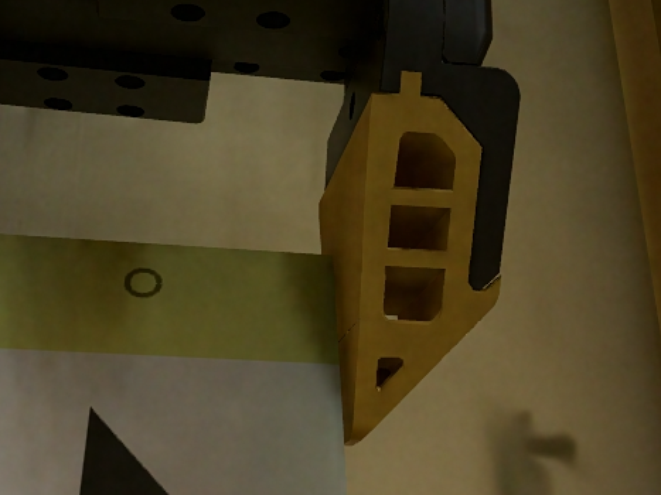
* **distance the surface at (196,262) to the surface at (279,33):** 1.9 in.
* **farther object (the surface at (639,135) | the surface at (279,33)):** The surface at (639,135).
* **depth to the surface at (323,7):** 7.2 in.
